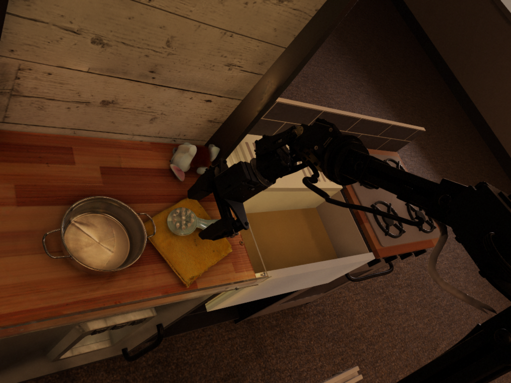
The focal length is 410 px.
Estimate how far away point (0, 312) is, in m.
0.396
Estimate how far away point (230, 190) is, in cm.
46.5
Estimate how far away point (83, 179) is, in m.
0.522
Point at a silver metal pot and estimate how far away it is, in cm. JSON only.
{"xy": [89, 217], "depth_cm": 49.9}
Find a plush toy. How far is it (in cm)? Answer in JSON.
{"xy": [184, 153], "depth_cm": 61.0}
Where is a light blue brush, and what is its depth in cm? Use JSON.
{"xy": [182, 215], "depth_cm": 54.5}
